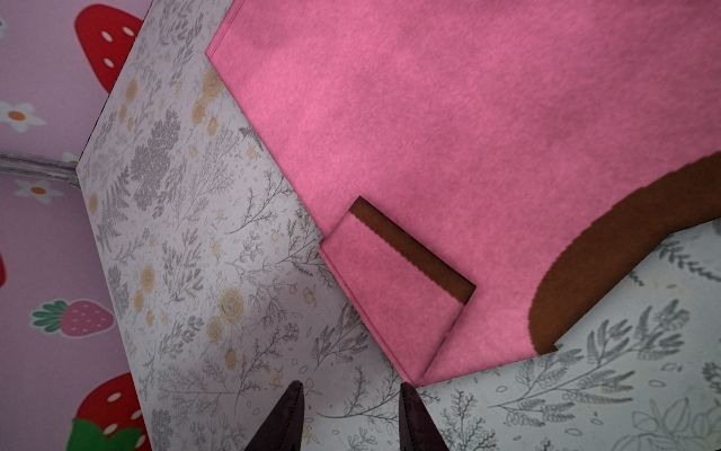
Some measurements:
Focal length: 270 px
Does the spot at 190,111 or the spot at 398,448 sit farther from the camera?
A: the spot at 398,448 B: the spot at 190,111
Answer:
B
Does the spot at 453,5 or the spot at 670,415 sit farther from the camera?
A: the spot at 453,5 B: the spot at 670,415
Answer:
A
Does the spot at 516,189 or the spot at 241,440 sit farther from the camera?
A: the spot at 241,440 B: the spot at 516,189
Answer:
A
